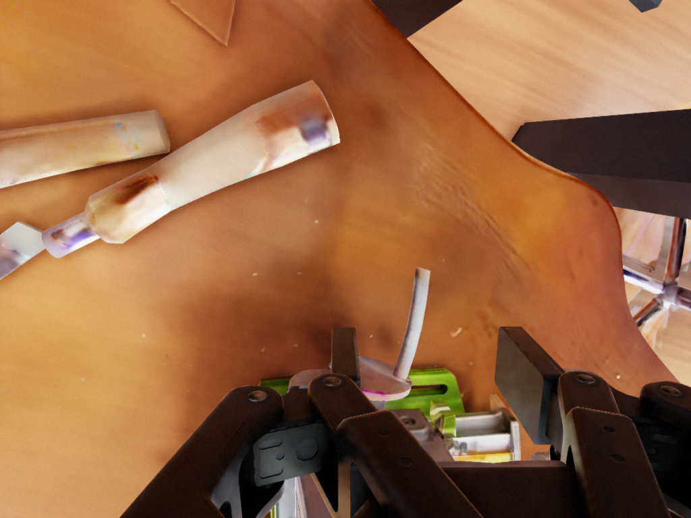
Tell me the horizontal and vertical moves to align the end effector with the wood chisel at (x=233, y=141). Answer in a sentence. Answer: Go 8.2 cm left and 7.2 cm up.
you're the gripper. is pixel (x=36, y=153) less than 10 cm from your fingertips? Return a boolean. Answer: False
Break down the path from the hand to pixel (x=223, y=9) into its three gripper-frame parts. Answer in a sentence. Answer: It needs 8.8 cm left, 13.7 cm up and 11.0 cm forward.
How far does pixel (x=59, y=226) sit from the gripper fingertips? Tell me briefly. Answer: Something like 19.3 cm.
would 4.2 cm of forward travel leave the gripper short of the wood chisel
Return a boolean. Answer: True
